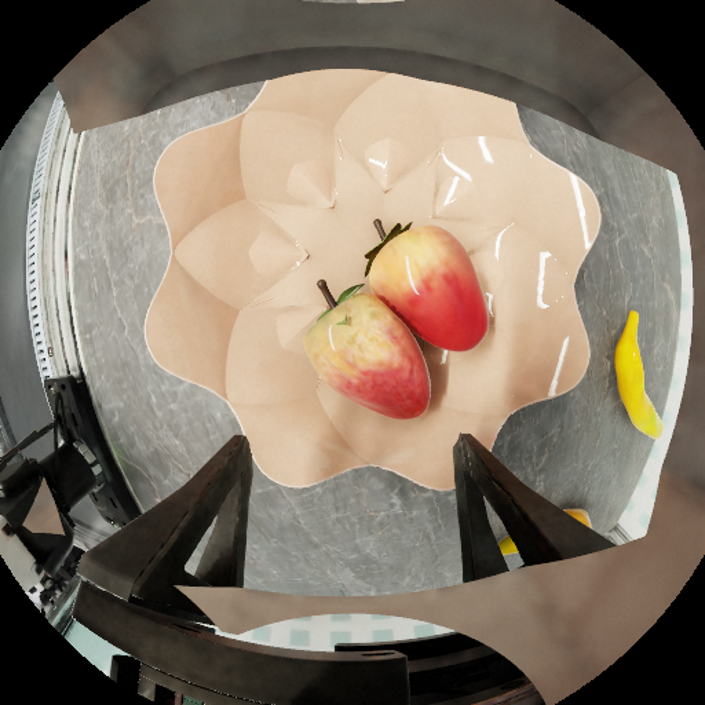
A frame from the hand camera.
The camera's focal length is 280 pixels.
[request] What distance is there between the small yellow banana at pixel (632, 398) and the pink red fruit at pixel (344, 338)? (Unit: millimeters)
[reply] 288 millimeters.
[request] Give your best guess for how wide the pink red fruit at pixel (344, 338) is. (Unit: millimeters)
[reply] 47 millimeters.
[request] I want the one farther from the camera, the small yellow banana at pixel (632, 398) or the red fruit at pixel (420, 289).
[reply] The small yellow banana.
